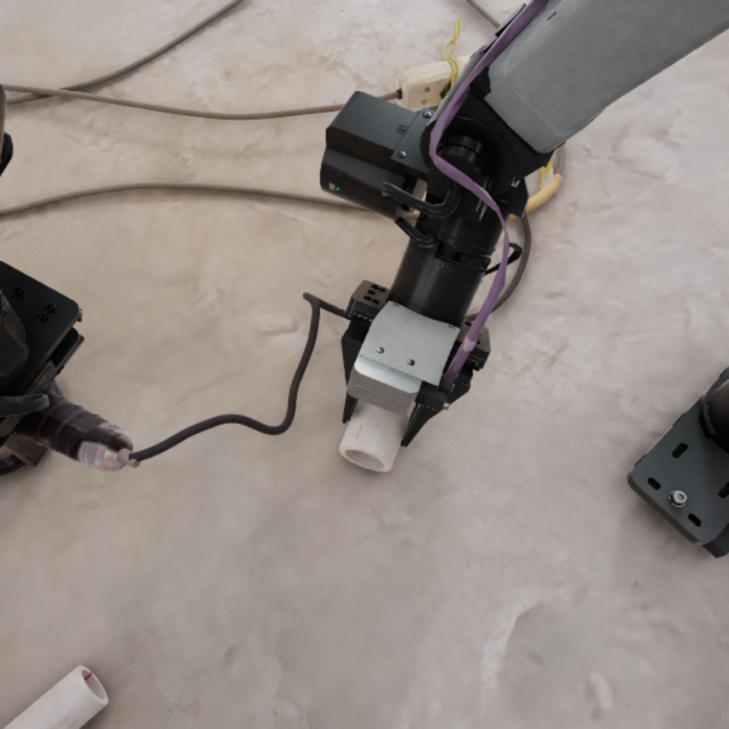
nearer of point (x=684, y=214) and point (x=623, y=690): Point (x=623, y=690)
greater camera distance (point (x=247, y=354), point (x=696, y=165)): Point (x=696, y=165)
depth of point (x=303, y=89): 0.699 meters
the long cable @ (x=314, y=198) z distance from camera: 0.625 meters
